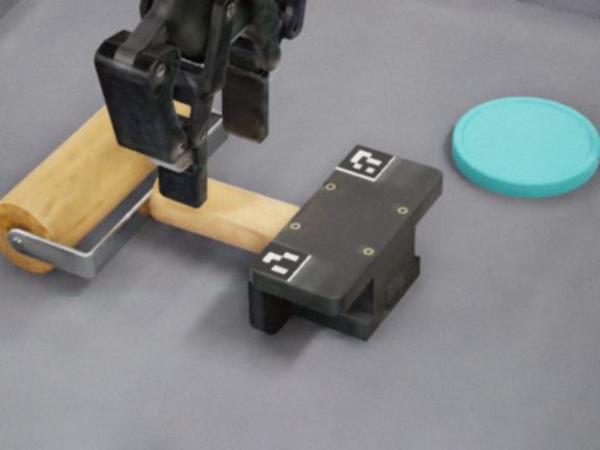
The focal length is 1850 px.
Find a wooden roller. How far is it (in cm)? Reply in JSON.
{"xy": [347, 263], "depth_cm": 79.4}
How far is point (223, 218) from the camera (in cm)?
84.5
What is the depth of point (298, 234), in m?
0.810
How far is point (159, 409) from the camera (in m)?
0.790
